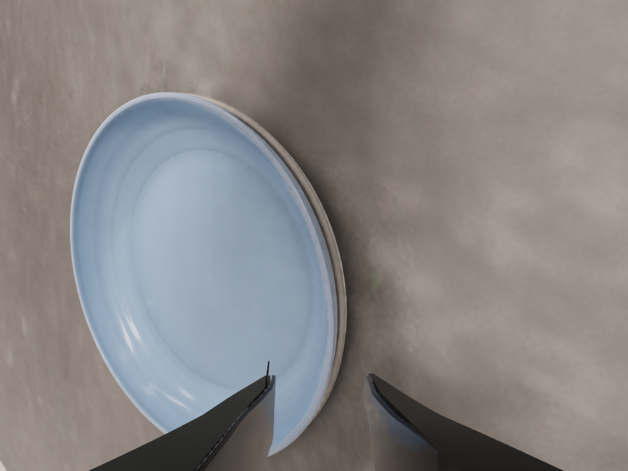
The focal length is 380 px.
In three-dimensional space, how far apart are the surface at column 277, row 465 and the blue plate near column 179, row 225? Use meters.
Answer: 0.160 m.
In three-dimensional space, how far apart are the surface at column 394, row 157 and the surface at column 397, row 311? Use meters.
Answer: 0.071 m.
In three-dimensional space, how far apart are the surface at column 57, row 40 and the surface at column 186, row 381? Use meters.
Answer: 0.256 m.
In three-dimensional space, how far apart are the surface at column 186, row 449 and the surface at column 519, row 31? Use meters.
Answer: 0.161 m.
depth from camera for the surface at column 519, row 31
Use meters.
Answer: 0.135 m.
How far does the surface at column 397, row 311 lie from the point of view of this shot? Use meters.
Answer: 0.178 m.
Along the viewing direction, how far away is the surface at column 186, row 449? Use meters.
Answer: 0.069 m.
